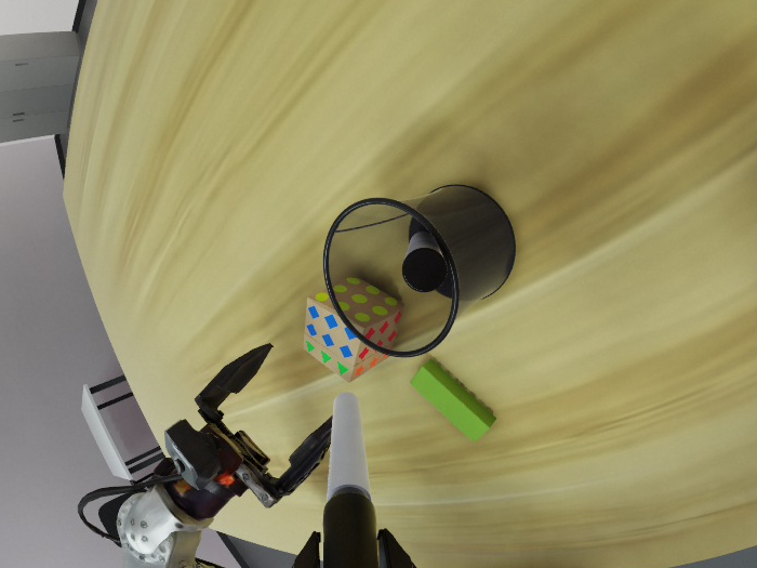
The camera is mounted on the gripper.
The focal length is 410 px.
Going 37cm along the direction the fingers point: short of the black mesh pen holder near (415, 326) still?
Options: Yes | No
No
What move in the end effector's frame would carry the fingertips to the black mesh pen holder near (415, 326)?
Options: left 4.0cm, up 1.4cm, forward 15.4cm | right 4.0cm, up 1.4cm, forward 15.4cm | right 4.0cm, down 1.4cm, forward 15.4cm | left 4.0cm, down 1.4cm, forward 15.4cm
right 4.0cm, down 1.4cm, forward 15.4cm
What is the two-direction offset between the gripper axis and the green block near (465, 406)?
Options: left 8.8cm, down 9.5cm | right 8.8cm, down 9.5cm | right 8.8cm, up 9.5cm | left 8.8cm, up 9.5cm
right 8.8cm, down 9.5cm
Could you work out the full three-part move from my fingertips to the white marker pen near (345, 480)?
Left 0.2cm, up 0.2cm, forward 2.1cm
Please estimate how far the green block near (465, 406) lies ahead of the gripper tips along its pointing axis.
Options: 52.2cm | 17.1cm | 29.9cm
17.1cm
